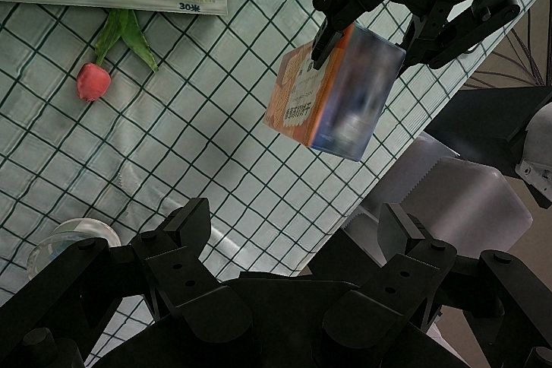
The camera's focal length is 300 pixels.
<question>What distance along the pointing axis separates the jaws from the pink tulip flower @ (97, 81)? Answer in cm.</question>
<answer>25.7 centimetres more.</answer>
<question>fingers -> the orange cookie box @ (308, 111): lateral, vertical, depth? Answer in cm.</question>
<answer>Shift 0.9 centimetres right, 3.9 centimetres up and 10.8 centimetres forward.</answer>
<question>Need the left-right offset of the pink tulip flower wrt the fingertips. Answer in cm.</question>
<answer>Estimate: 25.4 centimetres left.</answer>
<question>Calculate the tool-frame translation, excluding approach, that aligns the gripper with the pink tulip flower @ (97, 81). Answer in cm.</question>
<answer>In the tool frame, pointing the fingers straight at the pink tulip flower @ (97, 81) calls for a shift of 25.4 centimetres left and 5.9 centimetres up.</answer>
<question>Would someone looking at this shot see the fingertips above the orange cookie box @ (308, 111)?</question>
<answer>No.</answer>
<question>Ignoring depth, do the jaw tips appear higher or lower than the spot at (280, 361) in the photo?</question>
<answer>The jaw tips are higher in the photo.</answer>
